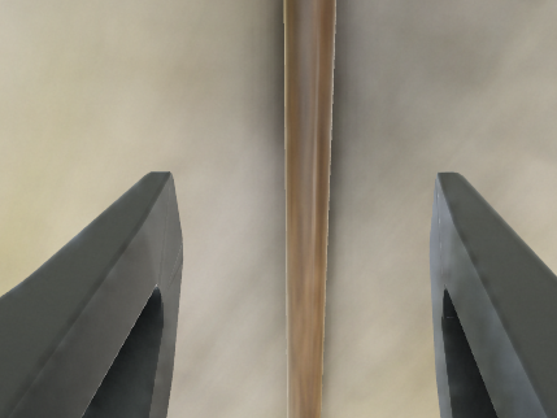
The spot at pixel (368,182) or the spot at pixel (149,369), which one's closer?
the spot at pixel (149,369)
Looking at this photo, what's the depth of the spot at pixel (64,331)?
2.9 in
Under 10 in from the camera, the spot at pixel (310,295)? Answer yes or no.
yes
